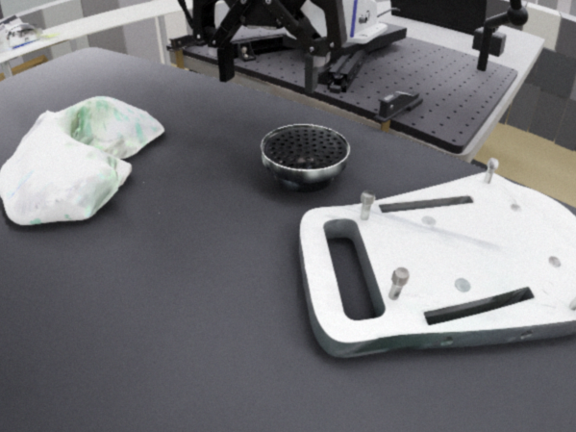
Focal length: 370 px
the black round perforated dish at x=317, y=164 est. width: 82 mm
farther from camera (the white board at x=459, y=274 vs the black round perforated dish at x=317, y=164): The black round perforated dish
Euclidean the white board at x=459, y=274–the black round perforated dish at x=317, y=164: 162 mm
